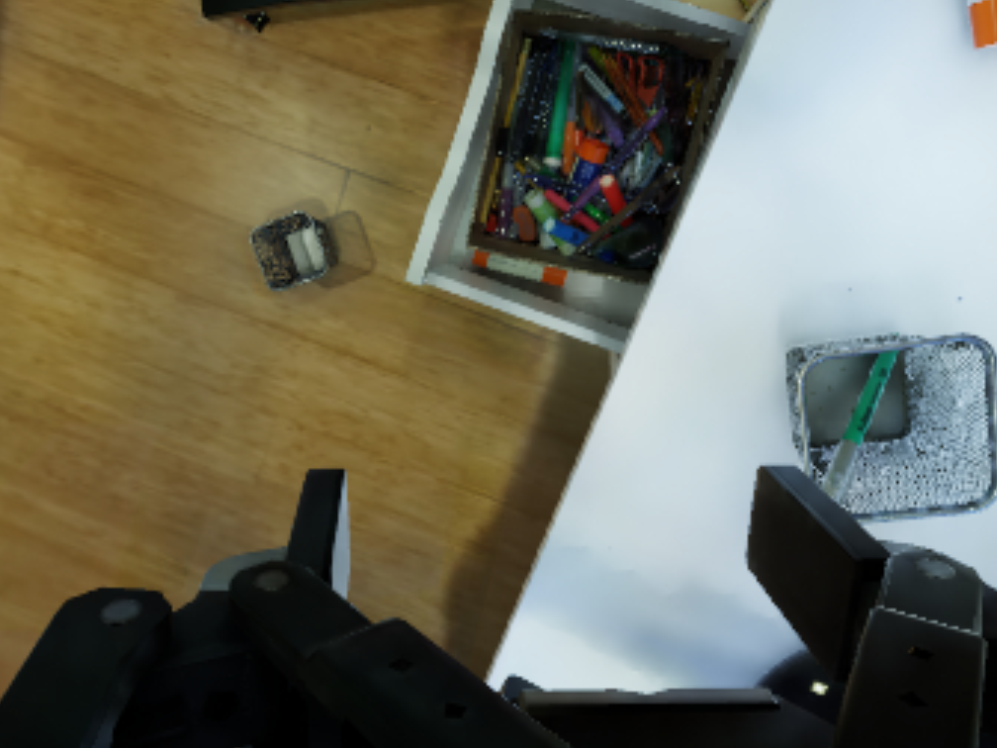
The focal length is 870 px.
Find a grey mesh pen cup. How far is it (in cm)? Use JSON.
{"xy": [823, 414], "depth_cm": 57.6}
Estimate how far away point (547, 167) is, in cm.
90.2
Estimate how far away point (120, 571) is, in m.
1.57
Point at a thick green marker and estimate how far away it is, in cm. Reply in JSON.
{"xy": [550, 152], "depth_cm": 89.8}
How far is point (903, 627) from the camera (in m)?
0.10
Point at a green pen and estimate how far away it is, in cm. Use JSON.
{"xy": [856, 428], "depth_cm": 51.1}
